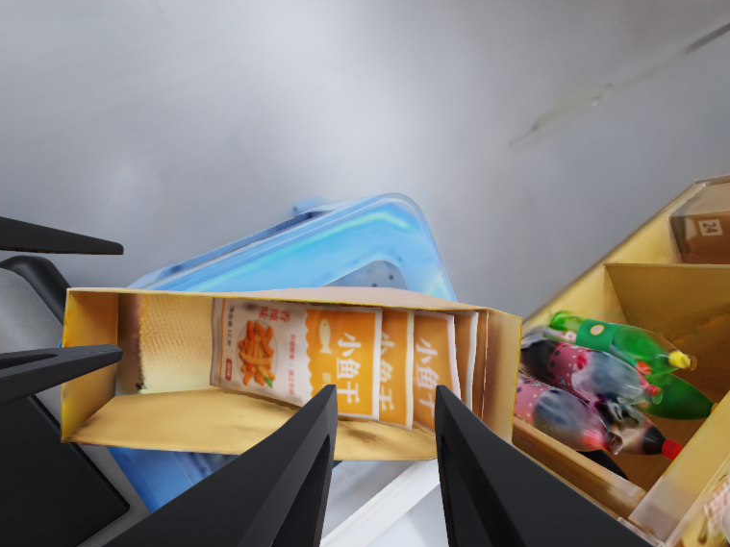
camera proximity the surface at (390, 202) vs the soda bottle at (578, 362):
the surface at (390, 202)
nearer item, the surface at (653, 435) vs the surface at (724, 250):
the surface at (653, 435)
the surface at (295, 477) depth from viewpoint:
6.9 cm
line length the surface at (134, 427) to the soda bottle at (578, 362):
73.8 cm
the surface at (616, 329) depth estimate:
71.6 cm
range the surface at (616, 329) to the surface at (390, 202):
70.5 cm
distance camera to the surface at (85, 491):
43.5 cm
